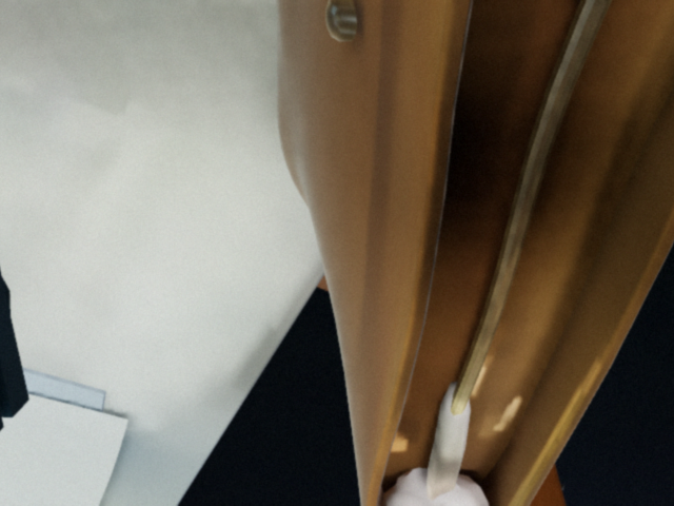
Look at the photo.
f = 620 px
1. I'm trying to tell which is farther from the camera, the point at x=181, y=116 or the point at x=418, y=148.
the point at x=181, y=116
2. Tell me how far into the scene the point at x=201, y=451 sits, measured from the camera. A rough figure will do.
64cm
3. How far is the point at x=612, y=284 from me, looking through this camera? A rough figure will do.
13cm
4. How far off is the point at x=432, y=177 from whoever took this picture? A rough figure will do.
10cm
